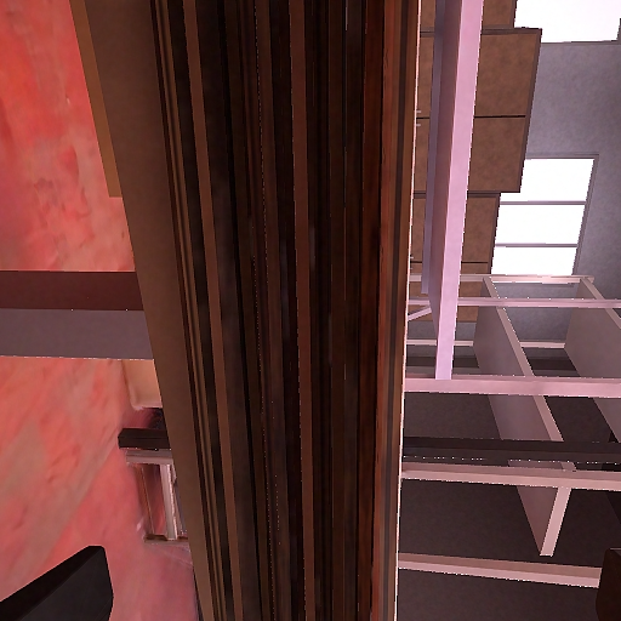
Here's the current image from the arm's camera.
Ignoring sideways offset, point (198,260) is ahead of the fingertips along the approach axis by two inches.
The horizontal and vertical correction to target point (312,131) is zero inches to the left and three inches up.
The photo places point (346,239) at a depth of five inches.
